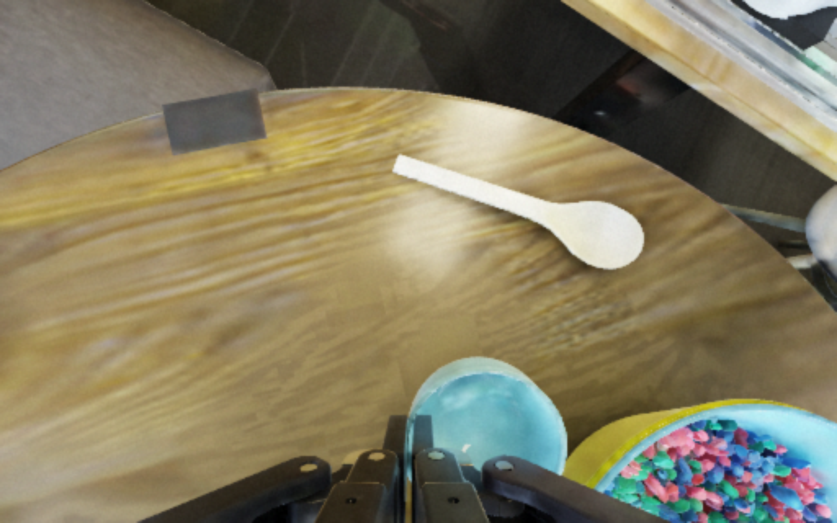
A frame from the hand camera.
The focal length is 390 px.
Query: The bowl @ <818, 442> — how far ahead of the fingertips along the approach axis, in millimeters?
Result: 23mm.
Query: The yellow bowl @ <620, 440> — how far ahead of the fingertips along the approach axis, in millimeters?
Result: 17mm.
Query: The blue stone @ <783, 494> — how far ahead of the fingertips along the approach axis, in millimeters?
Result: 34mm.
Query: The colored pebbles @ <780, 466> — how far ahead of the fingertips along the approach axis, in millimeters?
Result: 37mm.
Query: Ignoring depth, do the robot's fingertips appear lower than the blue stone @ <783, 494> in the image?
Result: No.
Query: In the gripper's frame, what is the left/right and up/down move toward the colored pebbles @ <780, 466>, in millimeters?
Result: Go 178mm to the right and 27mm down.
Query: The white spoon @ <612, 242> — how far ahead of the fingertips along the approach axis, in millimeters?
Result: 70mm.
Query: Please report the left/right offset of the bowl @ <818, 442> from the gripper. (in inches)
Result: My estimate is 7.2in to the right.
